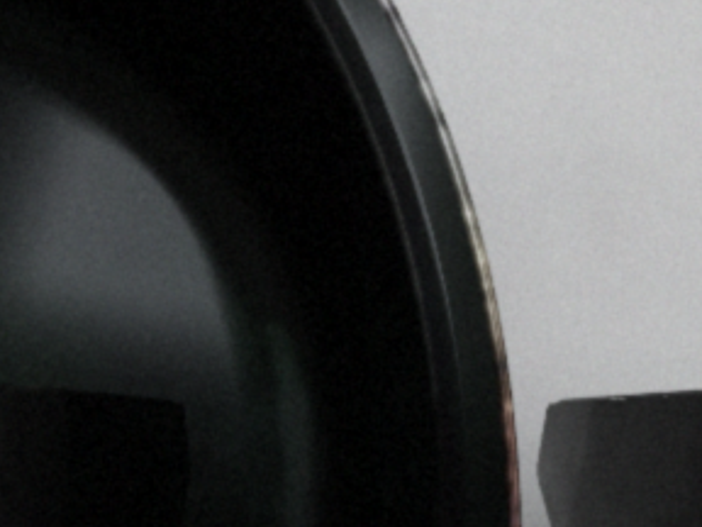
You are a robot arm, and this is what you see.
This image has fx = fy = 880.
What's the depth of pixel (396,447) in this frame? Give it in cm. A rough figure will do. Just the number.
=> 12
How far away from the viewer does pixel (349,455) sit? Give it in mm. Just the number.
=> 137
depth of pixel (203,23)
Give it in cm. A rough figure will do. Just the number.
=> 13
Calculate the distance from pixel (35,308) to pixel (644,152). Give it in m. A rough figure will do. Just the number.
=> 0.11
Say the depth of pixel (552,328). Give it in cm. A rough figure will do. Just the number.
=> 15
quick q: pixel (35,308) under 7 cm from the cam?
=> no
